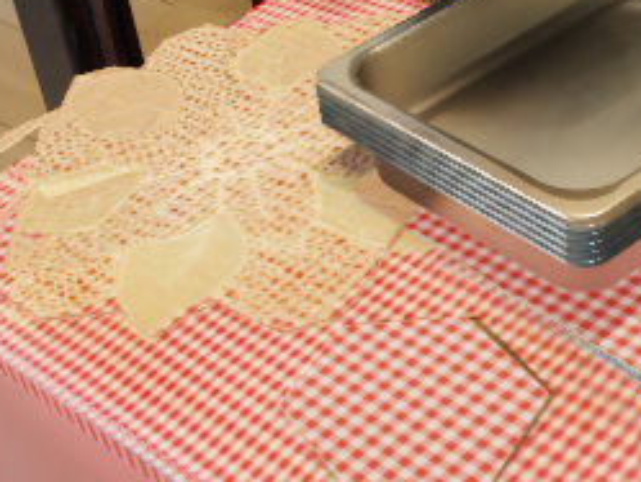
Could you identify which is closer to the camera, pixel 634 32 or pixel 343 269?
pixel 343 269

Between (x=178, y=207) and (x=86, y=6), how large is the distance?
0.598 metres

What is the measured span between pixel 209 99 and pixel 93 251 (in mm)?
208

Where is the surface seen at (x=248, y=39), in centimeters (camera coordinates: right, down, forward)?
(-6.6, -18.3, 123.2)

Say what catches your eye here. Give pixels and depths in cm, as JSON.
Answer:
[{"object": "beige lace doily", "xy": [119, 184], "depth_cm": 108.5}]

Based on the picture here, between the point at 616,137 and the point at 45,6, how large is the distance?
797mm

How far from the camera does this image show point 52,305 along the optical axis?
3.205 ft

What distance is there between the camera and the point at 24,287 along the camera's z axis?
998mm

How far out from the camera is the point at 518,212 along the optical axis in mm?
871

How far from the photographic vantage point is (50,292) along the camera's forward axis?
0.989 m

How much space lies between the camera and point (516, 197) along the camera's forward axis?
0.862 m

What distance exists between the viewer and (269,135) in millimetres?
1108

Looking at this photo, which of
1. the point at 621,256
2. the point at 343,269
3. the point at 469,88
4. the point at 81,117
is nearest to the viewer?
the point at 621,256

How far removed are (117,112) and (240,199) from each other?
187 millimetres

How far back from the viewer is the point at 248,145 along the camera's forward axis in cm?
110.1

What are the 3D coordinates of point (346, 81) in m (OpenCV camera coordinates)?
(0.018, -0.114, 0.978)

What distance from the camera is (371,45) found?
1011 millimetres
